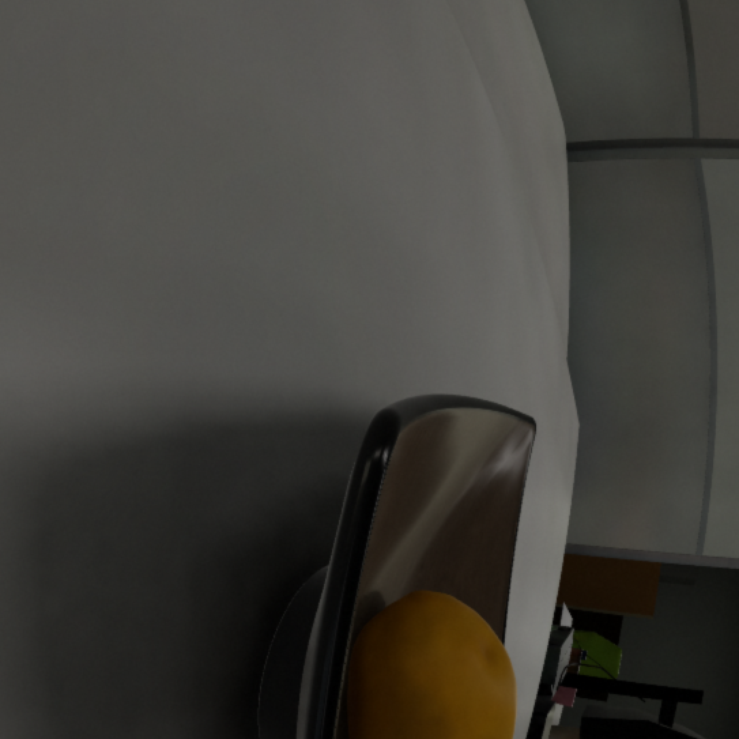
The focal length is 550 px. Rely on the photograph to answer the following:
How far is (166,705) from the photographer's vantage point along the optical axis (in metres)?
0.127

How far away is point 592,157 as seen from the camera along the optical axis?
1221 mm

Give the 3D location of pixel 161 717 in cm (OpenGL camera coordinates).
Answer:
(-5.8, -9.6, -12.4)

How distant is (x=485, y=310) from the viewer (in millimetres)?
404

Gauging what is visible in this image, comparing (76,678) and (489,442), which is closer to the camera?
(76,678)

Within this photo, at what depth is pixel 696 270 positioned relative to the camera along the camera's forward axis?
1126 mm

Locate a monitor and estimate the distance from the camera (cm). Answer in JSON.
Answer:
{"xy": [638, 735], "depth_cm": 87.3}

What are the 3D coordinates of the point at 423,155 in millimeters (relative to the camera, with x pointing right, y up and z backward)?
(33, 126, -309)

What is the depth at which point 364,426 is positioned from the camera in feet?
0.767

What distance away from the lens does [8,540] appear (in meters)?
0.094

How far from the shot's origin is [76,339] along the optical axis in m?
0.114

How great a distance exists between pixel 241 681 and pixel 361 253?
0.175 m

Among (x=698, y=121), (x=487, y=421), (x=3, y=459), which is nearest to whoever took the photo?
(x=3, y=459)

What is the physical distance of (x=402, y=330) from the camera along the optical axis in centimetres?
27.1

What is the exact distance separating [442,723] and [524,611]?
1.643 ft

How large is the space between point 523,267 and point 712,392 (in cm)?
87.1

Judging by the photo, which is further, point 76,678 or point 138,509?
point 138,509

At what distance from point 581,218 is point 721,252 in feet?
1.135
